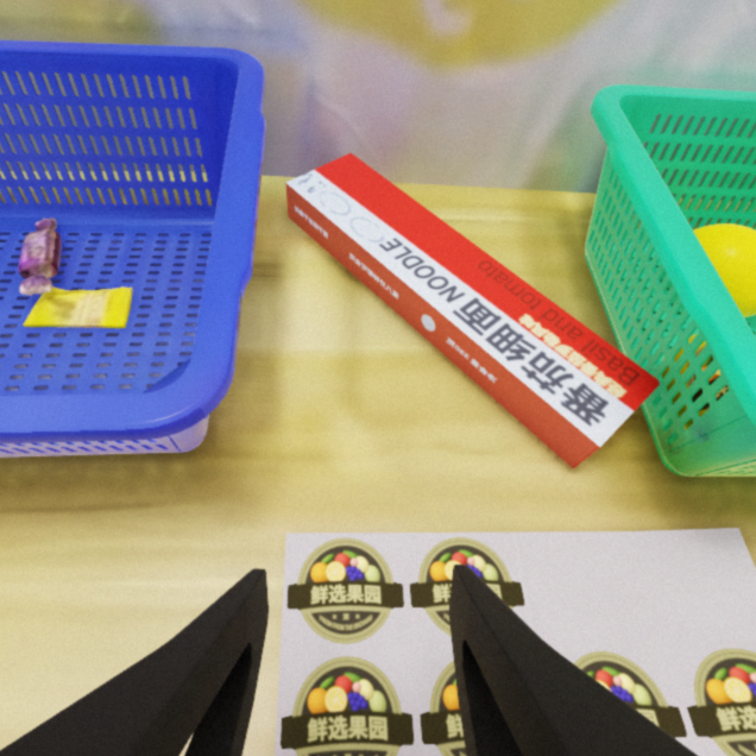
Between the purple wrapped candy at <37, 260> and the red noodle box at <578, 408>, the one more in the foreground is the red noodle box.
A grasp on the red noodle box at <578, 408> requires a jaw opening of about 7.1cm.
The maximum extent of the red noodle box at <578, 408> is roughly 27.3cm.
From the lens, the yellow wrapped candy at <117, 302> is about 30.5cm away.
